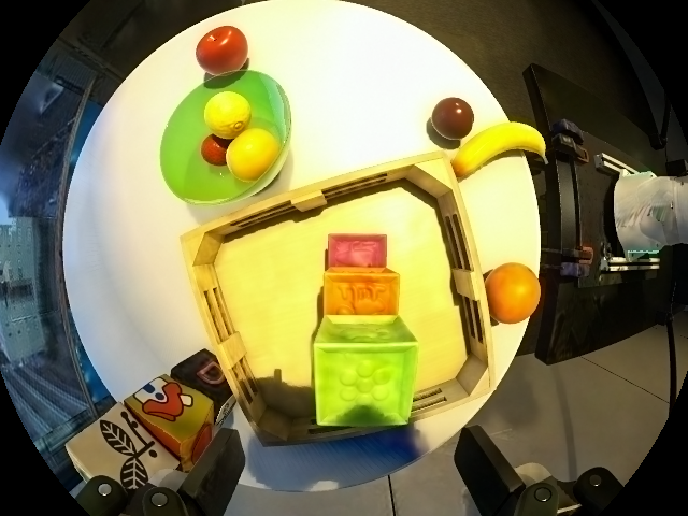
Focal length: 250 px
[request] What distance is the yellow lemon at (233,112) from the camera at (inches)?
[reply] 8.0 in.
[request] how far away is the orange block at (369,285) from the camera in this shot
Answer in inches.
[reply] 6.8 in.
[request] how far apart the yellow lemon at (233,112) and the orange fruit at (521,287)
Answer in inches.
[reply] 13.5 in.
[request] What distance is there between the yellow banana at (477,146) and the green block at (373,368) (inches)?
[reply] 10.2 in.
[request] Please compare the green block at (373,368) and the pink block at (348,246) and say which is nearer to the camera.
[reply] The green block.
[request] Estimate the distance between the camera and the orange fruit at (521,287). Answer in inches.
[reply] 8.3 in.
